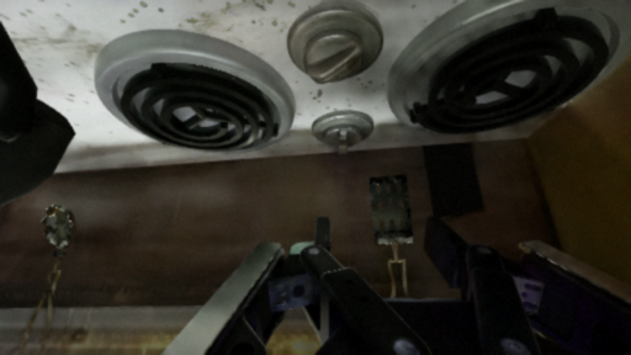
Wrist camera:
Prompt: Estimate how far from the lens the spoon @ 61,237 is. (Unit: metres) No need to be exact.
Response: Looks like 0.26 m.

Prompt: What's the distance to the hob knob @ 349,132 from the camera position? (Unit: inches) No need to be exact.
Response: I'd estimate 9 in.

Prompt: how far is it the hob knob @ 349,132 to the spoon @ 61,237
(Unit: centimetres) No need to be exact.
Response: The distance is about 28 cm.

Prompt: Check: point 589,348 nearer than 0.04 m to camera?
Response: Nope.

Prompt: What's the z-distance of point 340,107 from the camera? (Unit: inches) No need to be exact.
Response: Roughly 9 in.

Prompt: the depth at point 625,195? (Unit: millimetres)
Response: Roughly 182 mm from the viewpoint.

